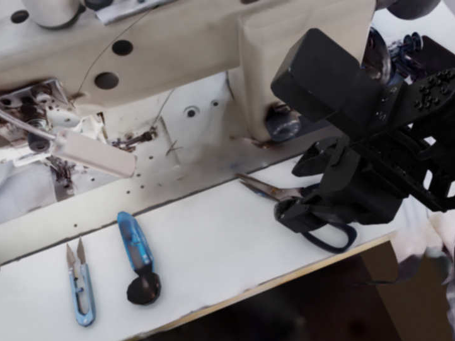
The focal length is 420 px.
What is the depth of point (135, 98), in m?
0.43
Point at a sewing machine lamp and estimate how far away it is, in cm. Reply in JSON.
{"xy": [88, 150], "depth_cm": 39.7}
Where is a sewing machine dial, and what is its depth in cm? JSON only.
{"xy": [278, 127], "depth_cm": 48.5}
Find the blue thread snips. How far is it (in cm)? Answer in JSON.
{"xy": [80, 317], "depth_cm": 46.7}
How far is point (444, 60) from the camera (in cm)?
58.2
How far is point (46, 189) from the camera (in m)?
0.55
